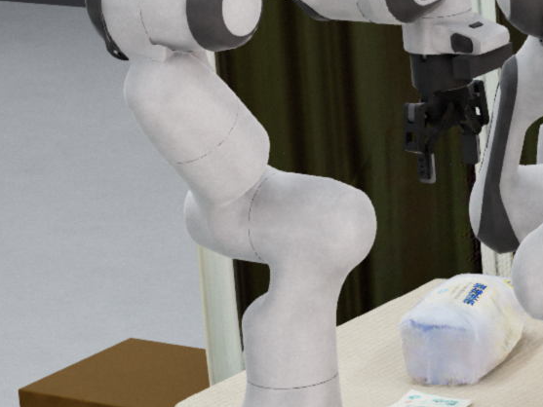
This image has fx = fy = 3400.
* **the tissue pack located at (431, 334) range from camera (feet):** 14.5
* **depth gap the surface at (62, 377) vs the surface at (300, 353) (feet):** 5.6
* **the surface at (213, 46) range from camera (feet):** 12.3
